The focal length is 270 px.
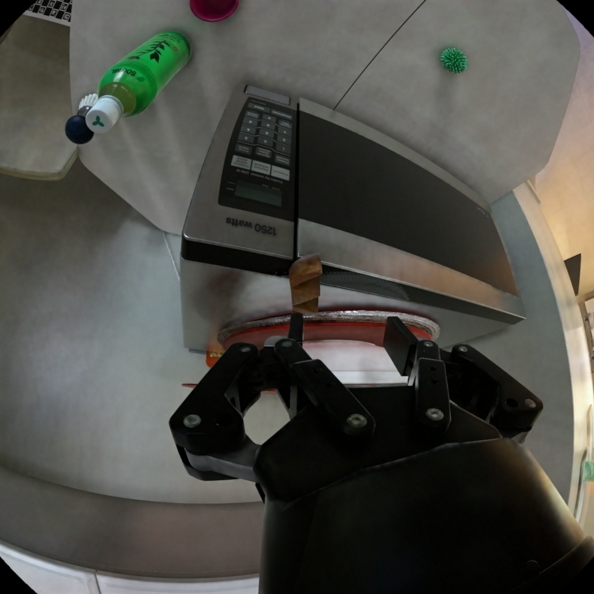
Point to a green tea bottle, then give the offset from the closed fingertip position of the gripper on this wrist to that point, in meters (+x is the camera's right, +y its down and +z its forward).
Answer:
(118, 84), offset (-0.197, -0.218, -0.013)

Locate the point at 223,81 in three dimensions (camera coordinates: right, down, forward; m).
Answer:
(-0.109, -0.319, 0.305)

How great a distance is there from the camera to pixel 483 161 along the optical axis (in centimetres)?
40.8

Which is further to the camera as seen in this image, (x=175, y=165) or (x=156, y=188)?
(x=156, y=188)

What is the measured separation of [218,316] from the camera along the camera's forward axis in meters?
0.347

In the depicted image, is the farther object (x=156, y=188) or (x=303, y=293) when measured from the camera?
(x=156, y=188)

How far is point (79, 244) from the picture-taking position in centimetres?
54.3

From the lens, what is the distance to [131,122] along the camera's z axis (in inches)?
13.60

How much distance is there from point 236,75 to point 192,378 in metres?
0.612

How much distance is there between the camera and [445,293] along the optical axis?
0.903 feet

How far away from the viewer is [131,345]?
544 millimetres

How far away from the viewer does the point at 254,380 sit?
4.68 inches

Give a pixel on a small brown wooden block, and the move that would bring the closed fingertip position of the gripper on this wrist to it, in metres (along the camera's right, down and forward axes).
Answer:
(306, 286), offset (-0.023, -0.027, 0.038)

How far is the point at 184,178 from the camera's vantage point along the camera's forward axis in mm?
492

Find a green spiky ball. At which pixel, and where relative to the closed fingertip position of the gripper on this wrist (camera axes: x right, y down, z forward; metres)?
(455, 61), offset (0.183, -0.337, 0.050)

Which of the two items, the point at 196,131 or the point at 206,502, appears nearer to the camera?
the point at 196,131

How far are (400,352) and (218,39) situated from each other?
0.422 metres

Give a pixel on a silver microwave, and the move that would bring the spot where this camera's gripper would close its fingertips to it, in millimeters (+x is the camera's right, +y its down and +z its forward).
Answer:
(326, 195), offset (-1, -118, 79)

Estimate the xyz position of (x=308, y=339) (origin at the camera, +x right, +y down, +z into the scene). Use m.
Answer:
(0.017, 0.063, 0.396)

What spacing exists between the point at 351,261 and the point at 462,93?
0.366 m
